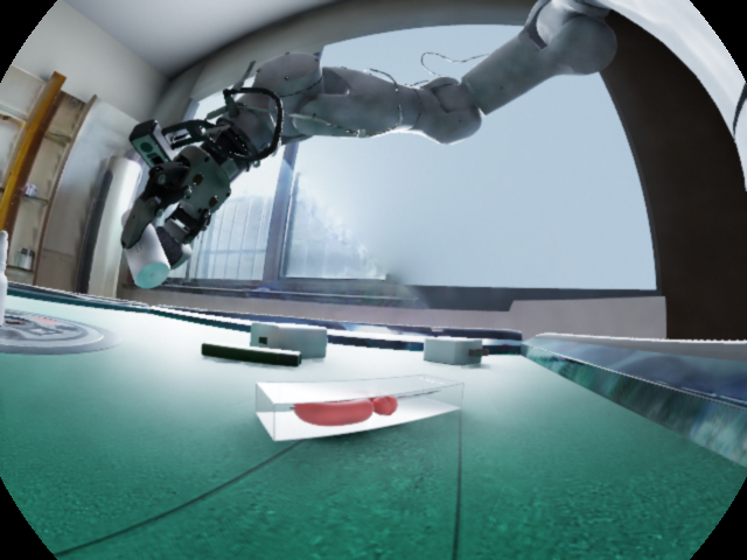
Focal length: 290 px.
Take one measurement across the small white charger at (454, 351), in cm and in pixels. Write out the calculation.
Physical size ~ 6.9 cm
Edge pixels: (423, 351), (489, 351)
Size in pixels = 489 - 423 = 66 px
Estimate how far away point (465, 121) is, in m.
0.43
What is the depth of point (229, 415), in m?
0.09
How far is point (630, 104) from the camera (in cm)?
84.3
